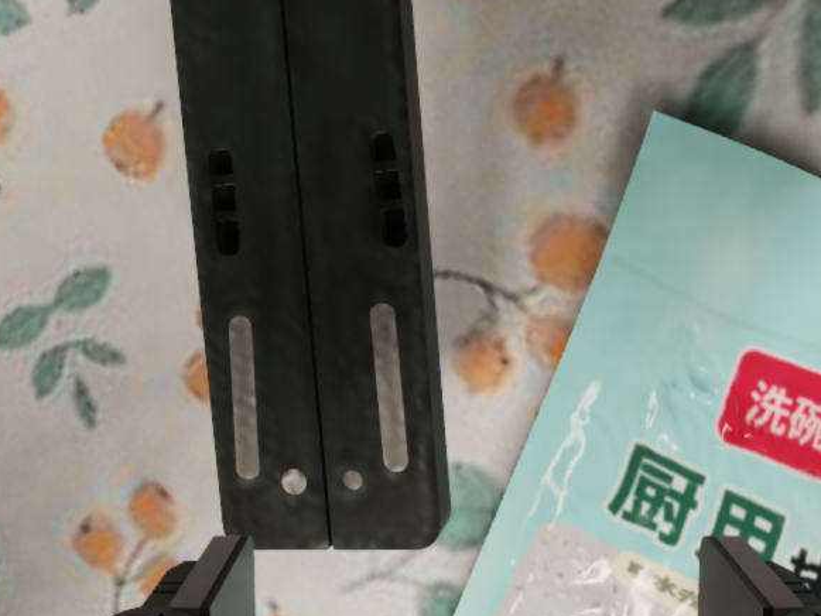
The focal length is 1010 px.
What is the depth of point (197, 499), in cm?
38.0
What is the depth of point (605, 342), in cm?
33.6
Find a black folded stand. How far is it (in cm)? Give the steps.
Location: (300, 149)
Edges: (187, 174), (423, 156)
Size in the image = √((423 − 187)² + (174 − 156)²) = 237 px
True size ≈ 6.2 cm
Distance = focal length × true size ÷ size in the image = 1010 × 6.2 ÷ 237 = 26.4 cm
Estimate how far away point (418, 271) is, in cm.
25.5
